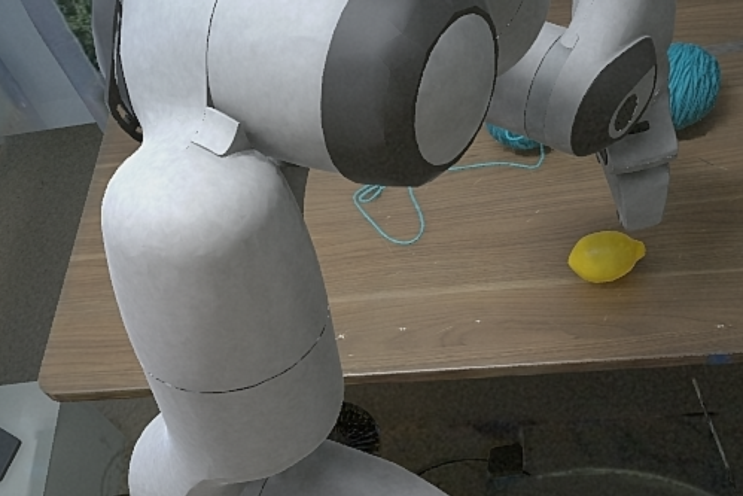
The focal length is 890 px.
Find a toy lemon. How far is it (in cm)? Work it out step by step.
Position in the image: (588, 258)
Edge pixels: (582, 277), (625, 234)
Size in the image = √((625 - 582)² + (277 - 234)²) = 61 px
True size ≈ 6.9 cm
Distance = focal length × true size / size in the image = 890 × 6.9 / 61 = 100.7 cm
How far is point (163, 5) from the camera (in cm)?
41.7
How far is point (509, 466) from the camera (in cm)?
187.7
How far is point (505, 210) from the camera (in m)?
1.161
